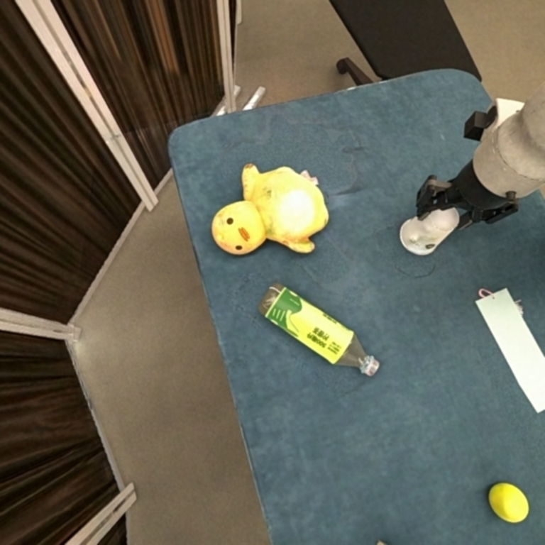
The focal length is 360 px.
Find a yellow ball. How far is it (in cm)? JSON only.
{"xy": [514, 503], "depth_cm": 53.7}
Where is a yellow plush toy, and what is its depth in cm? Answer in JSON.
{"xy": [295, 215], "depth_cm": 58.0}
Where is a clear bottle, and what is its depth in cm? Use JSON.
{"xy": [346, 353], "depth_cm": 56.9}
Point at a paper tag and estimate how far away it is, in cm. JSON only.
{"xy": [529, 362], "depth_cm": 64.3}
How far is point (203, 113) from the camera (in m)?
1.413
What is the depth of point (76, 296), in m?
1.206
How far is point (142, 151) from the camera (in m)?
1.197
